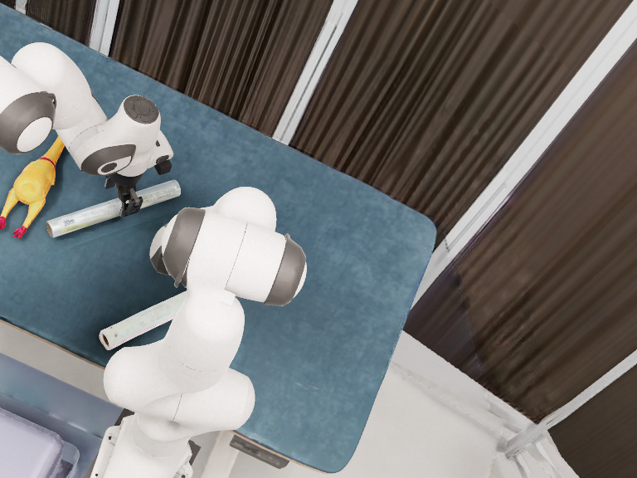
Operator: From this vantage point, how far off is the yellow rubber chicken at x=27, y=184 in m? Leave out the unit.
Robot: 2.24
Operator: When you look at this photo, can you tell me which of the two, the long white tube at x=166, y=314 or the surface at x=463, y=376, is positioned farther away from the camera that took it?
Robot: surface at x=463, y=376
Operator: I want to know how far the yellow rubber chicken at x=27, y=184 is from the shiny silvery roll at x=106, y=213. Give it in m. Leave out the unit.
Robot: 0.17
